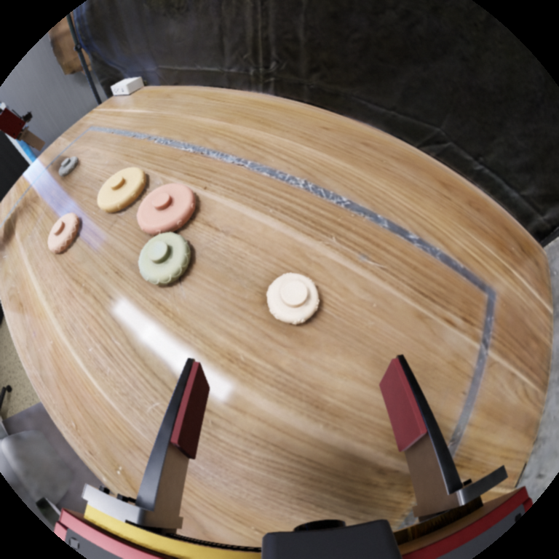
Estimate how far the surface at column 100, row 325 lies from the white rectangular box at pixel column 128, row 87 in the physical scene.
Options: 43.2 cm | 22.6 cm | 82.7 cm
82.7 cm
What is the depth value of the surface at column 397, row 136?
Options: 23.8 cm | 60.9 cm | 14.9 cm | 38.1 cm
38.1 cm
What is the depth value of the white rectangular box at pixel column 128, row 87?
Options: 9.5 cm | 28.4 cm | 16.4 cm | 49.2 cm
49.2 cm
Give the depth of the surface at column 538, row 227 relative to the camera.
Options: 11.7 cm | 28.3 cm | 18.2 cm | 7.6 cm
28.3 cm
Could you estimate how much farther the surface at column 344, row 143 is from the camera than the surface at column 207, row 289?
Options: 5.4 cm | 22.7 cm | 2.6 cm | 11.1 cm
11.1 cm
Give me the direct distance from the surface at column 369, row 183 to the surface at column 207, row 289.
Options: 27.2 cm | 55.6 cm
27.2 cm
